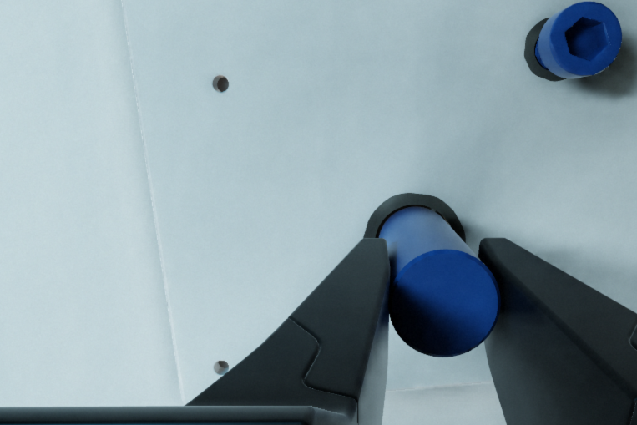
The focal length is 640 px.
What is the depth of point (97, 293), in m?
0.148
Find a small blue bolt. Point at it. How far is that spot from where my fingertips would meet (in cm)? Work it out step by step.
Where the fingertips would meet: pixel (422, 267), depth: about 11.0 cm
Small blue bolt: pixel (581, 30), depth: about 11.6 cm
Ahead = object depth - fingertip depth = 11.6 - 11.0 = 0.6 cm
Right of the fingertips: about 2.9 cm
Down from the fingertips: about -4.3 cm
Distance = sqrt(ahead^2 + right^2 + down^2) = sqrt(0.6^2 + 2.9^2 + (-4.3)^2) = 5.2 cm
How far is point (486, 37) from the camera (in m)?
0.130
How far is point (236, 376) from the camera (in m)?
0.062
